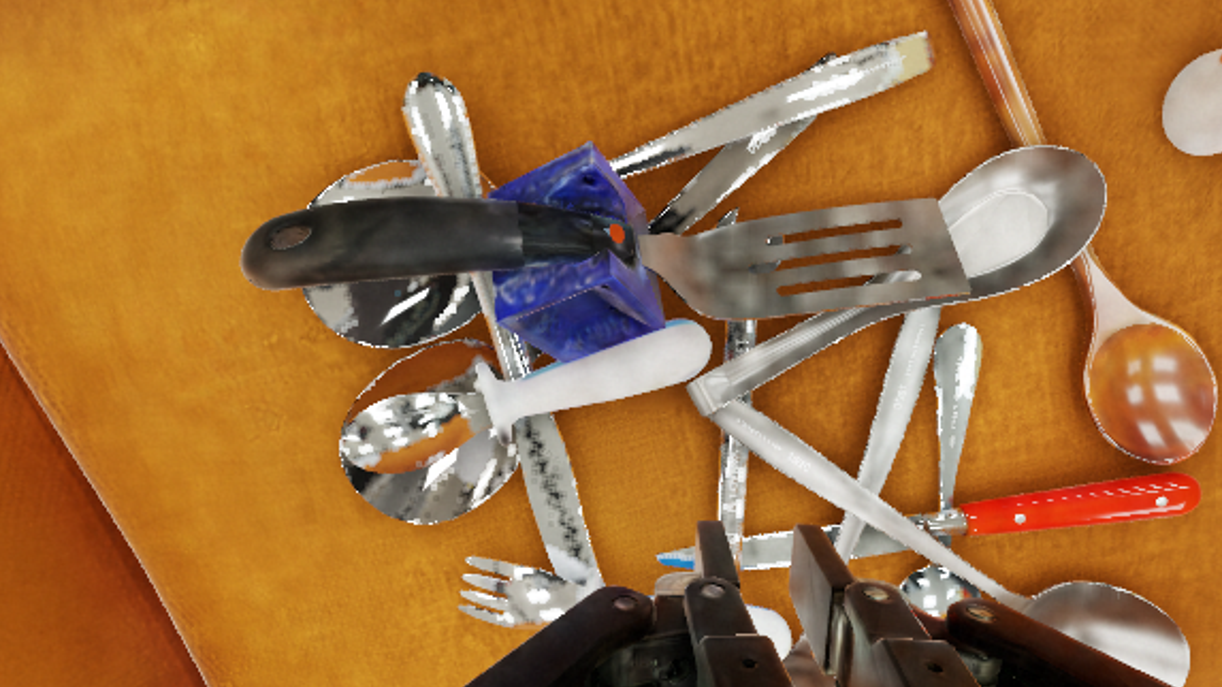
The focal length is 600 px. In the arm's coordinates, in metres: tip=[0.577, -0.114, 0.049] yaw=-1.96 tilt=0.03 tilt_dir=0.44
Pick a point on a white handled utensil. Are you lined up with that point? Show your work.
White handled utensil: pixel (391, 440)
Where the gripper would land: (727, 478)
Gap right in the image ≈ -0.116 m
Gap up in the image ≈ 0.022 m
Image right, in the arm's axes = (cos(yaw), sin(yaw)) = (cos(-1.96), sin(-1.96)) = (-0.379, -0.925)
Image up, in the arm's axes = (-sin(yaw), cos(yaw)) = (0.925, -0.379)
Move = gap right × image right + gap up × image up = -0.116 × (-0.379, -0.925) + 0.022 × (0.925, -0.379) = (0.064, 0.099) m
Goal = tip + move = (0.577, -0.114) + (0.064, 0.099) = (0.641, -0.015) m
Distance to move = √(0.064² + 0.099²) = 0.118 m
Lined up (within 0.02 m)? 0.118 ≥ 0.02, so no
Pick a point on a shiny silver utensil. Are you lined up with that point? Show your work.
Shiny silver utensil: pixel (779, 109)
Where the gripper would land: (727, 478)
Gap right in the image ≈ 0.008 m
Gap up in the image ≈ 0.134 m
Image right, in the arm's axes = (cos(yaw), sin(yaw)) = (cos(-1.96), sin(-1.96)) = (-0.379, -0.925)
Image up, in the arm's axes = (-sin(yaw), cos(yaw)) = (0.925, -0.379)
Move = gap right × image right + gap up × image up = 0.008 × (-0.379, -0.925) + 0.134 × (0.925, -0.379) = (0.121, -0.058) m
Goal = tip + move = (0.577, -0.114) + (0.121, -0.058) = (0.698, -0.172) m
Distance to move = √(0.121² + (-0.058)²) = 0.134 m
Lined up (within 0.02 m)? 0.134 ≥ 0.02, so no
